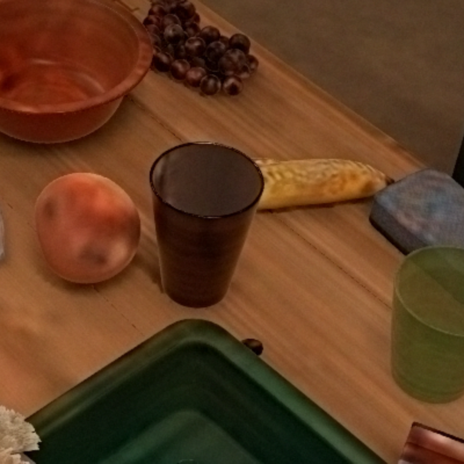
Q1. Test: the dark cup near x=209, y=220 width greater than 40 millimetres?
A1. yes

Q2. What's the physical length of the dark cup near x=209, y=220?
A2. 111 millimetres

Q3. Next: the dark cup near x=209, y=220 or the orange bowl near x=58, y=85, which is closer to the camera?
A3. the dark cup

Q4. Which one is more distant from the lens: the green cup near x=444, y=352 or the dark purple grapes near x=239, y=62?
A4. the dark purple grapes

